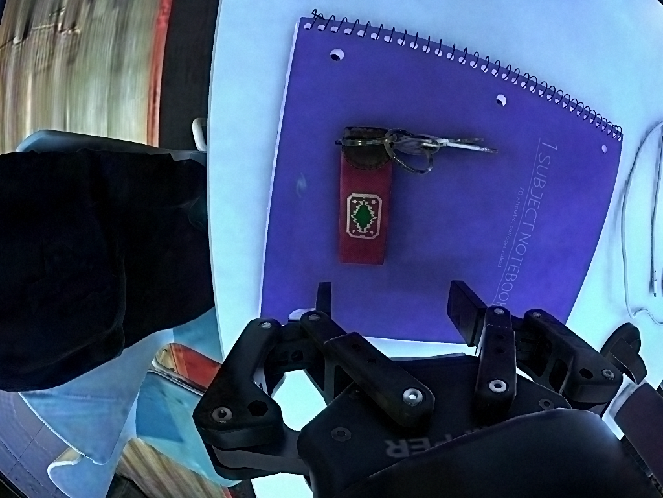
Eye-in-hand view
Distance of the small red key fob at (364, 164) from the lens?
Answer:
0.160 m
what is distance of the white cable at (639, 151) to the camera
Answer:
0.165 m
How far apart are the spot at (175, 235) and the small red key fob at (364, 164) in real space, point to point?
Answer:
0.317 m
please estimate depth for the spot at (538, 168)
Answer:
0.172 m
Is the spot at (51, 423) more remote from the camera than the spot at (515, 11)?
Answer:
yes
